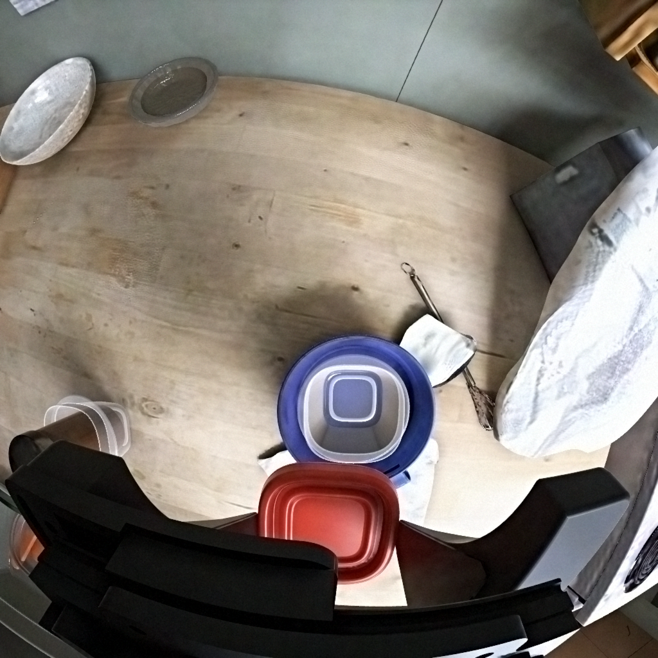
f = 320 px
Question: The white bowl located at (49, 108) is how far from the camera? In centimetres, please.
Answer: Approximately 23.2 centimetres

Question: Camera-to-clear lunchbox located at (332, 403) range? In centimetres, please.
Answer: Approximately 25.6 centimetres

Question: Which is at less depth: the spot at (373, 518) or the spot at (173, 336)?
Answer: The spot at (373, 518)

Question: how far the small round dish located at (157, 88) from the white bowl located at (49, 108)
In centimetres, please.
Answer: Approximately 17.1 centimetres

